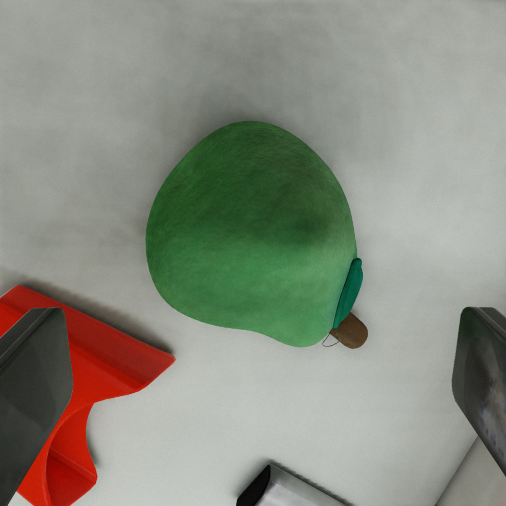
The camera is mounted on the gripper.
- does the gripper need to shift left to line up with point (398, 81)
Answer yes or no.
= No
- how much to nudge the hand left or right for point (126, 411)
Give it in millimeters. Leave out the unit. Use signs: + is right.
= -59
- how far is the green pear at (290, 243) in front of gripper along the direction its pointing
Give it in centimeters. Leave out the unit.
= 1.9
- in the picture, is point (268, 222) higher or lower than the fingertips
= Higher
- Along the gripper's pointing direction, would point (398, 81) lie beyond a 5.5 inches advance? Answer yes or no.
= No
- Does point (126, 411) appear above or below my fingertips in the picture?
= Below
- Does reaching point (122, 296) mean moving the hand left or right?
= left
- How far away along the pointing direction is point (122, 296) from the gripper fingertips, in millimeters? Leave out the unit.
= 77
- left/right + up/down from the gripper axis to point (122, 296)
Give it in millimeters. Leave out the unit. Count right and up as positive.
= -56, -25
